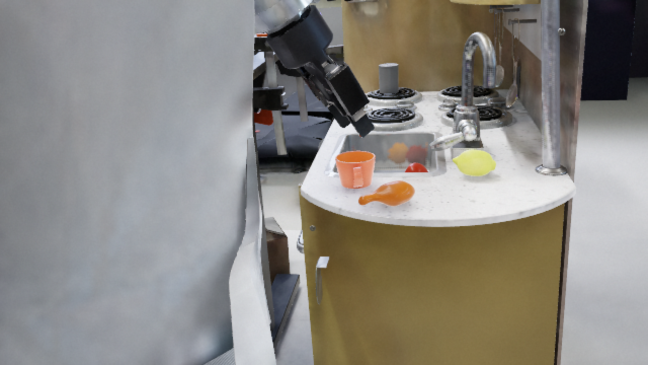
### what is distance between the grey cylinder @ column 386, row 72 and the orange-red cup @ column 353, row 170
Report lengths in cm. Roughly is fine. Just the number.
58

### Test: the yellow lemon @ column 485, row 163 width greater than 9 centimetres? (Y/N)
N.

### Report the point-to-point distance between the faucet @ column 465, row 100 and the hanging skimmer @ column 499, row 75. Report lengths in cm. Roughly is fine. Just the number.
27

